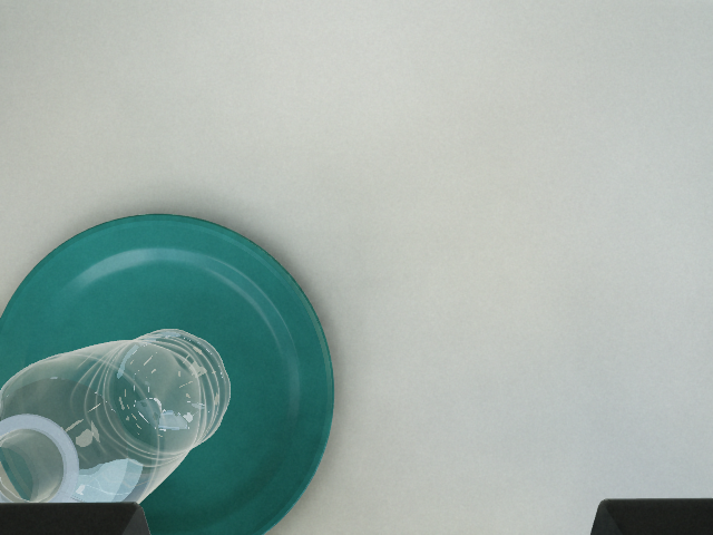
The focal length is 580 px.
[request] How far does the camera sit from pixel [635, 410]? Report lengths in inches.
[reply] 11.2 in
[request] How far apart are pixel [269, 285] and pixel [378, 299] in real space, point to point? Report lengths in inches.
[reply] 2.2 in
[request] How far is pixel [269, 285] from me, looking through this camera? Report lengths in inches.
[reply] 11.0 in
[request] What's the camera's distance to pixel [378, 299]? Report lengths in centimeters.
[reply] 29.1 cm
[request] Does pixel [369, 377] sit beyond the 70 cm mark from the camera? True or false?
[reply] false
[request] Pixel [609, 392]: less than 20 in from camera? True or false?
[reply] true
